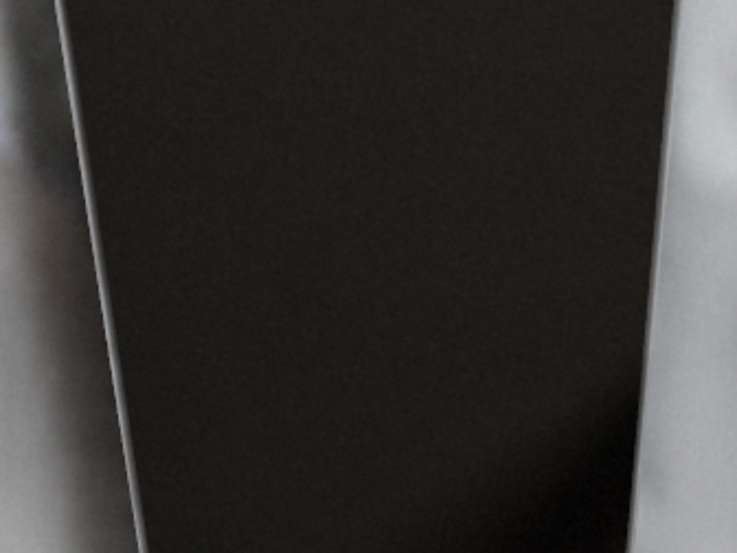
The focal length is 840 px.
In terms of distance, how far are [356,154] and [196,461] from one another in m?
0.047

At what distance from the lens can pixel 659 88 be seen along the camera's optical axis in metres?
0.097

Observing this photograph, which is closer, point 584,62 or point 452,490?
point 584,62

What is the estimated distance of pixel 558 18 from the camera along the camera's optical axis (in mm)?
94

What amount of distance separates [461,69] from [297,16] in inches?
0.79

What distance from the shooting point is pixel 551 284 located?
0.348ft

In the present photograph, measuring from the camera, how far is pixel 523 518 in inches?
4.69

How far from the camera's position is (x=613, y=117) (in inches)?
3.87

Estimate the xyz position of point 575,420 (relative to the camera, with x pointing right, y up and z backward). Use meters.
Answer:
(0.028, -0.019, -0.113)

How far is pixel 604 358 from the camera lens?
0.361ft

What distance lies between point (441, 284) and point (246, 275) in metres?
0.025

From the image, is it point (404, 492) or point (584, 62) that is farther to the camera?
point (404, 492)

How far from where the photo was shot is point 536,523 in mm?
119

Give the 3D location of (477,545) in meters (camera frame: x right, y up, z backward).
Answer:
(0.016, -0.038, -0.121)

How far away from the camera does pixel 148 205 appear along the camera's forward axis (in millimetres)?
102
